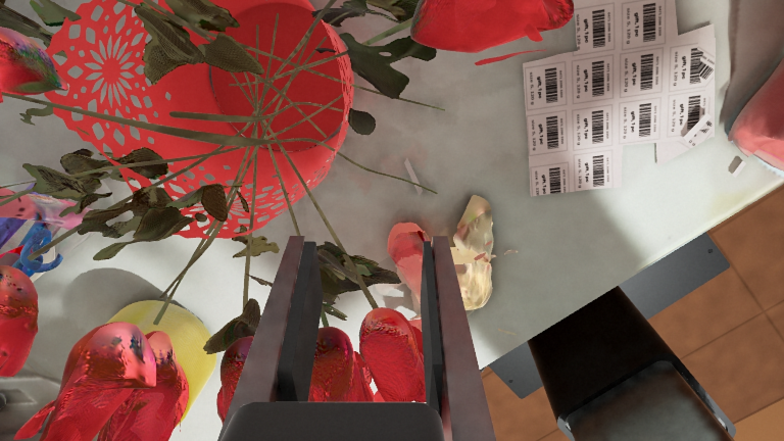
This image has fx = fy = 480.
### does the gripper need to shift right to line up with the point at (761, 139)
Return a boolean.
true

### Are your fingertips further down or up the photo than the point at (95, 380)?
up

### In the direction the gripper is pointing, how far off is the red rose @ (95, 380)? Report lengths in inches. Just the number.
0.7

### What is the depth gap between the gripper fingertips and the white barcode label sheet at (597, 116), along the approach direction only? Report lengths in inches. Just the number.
10.8

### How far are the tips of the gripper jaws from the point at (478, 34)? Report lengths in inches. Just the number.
3.5

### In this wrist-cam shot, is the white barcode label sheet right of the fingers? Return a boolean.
true

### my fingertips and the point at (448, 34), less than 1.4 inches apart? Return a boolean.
false

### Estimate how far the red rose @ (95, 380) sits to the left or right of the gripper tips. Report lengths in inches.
4.7 left

